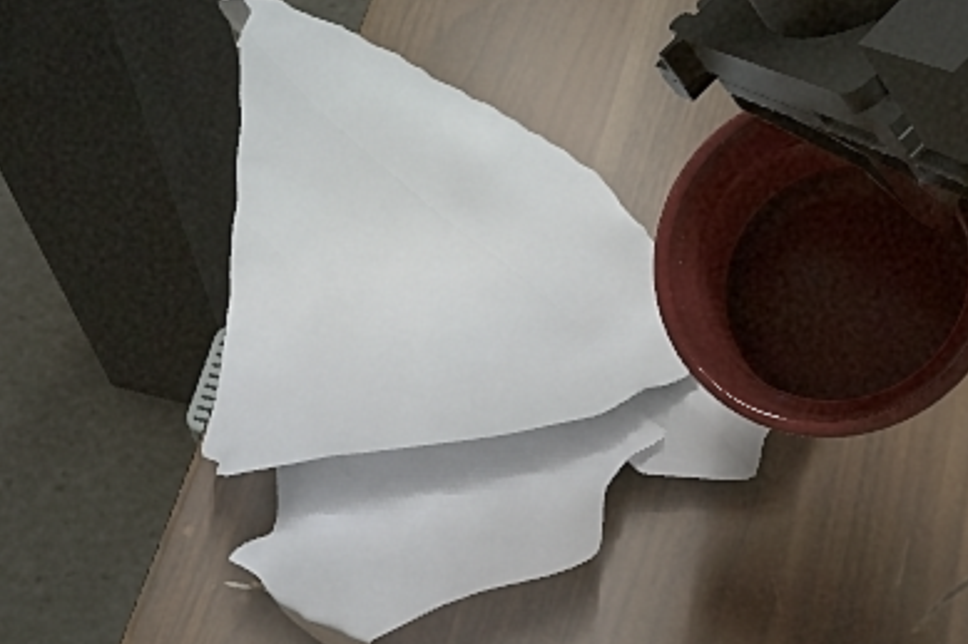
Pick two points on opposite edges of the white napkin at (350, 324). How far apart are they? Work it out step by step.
Real size ≈ 16.7 cm
Edges: (211, 413), (591, 171)
Size in the image = √((591 - 211)² + (413 - 171)²) = 451 px
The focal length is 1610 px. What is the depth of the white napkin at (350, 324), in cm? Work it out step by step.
Distance from the camera = focal length × real size / size in the image = 1610 × 16.7 / 451 = 59.6 cm
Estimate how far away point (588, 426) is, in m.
0.571
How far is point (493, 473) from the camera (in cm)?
55.8
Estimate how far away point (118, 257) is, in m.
1.278
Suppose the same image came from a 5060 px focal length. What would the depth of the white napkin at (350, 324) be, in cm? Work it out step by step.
Distance from the camera = focal length × real size / size in the image = 5060 × 16.7 / 451 = 187.4 cm
